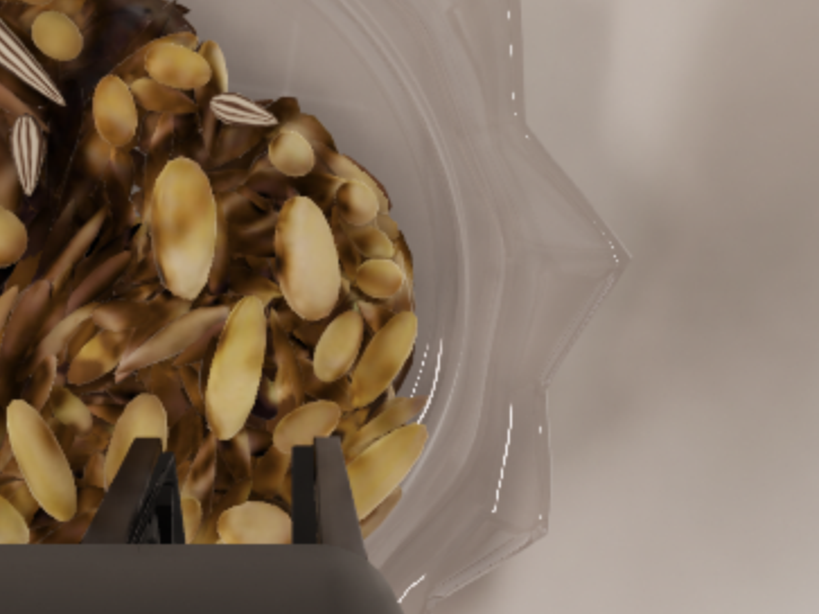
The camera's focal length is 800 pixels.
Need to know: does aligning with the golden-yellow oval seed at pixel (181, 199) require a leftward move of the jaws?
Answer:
Yes
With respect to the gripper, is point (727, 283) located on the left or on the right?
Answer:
That's right.
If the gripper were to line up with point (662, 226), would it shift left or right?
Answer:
Right, as far as I can tell.
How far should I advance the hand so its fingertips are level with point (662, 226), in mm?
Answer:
62 mm in the pointing direction.
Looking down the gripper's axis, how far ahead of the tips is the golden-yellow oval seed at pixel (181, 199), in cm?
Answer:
3.7 cm more.
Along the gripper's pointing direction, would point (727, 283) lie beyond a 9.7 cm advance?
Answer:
No
